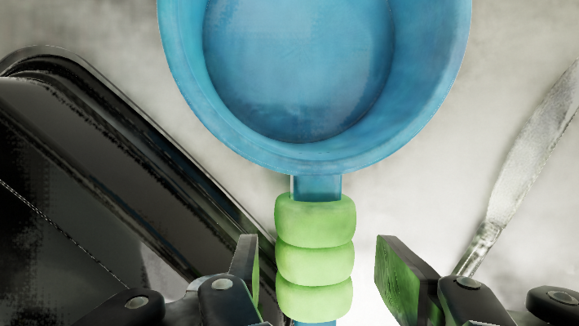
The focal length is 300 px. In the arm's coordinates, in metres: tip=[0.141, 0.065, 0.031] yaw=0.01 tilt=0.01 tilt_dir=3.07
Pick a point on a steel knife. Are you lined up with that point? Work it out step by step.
Steel knife: at (574, 82)
Going straight down, the gripper lands at: (316, 250)
Error right in the image ≈ 0.134 m
Error up in the image ≈ 0.074 m
Image right, in the arm's axes = (cos(yaw), sin(yaw)) = (cos(0.01), sin(0.01)) = (1.000, 0.010)
Image up, in the arm's axes = (-sin(yaw), cos(yaw)) = (-0.010, 1.000)
Move = error right × image right + error up × image up = 0.134 × (1.000, 0.010) + 0.074 × (-0.010, 1.000) = (0.133, 0.075) m
Goal = tip + move = (0.141, 0.065) + (0.133, 0.075) = (0.274, 0.140) m
Length of the move = √(0.133² + 0.075²) = 0.153 m
Lined up (within 0.02 m)? 0.153 ≥ 0.02, so no
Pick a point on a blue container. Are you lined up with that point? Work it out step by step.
Blue container: at (258, 53)
Going straight down, the gripper lands at: (316, 250)
Error right in the image ≈ -0.026 m
Error up in the image ≈ 0.088 m
Image right, in the arm's axes = (cos(yaw), sin(yaw)) = (cos(0.01), sin(0.01)) = (1.000, 0.010)
Image up, in the arm's axes = (-sin(yaw), cos(yaw)) = (-0.010, 1.000)
Move = error right × image right + error up × image up = -0.026 × (1.000, 0.010) + 0.088 × (-0.010, 1.000) = (-0.027, 0.088) m
Goal = tip + move = (0.141, 0.065) + (-0.027, 0.088) = (0.114, 0.153) m
Length of the move = √((-0.027)² + 0.088²) = 0.092 m
Lined up (within 0.02 m)? 0.092 ≥ 0.02, so no
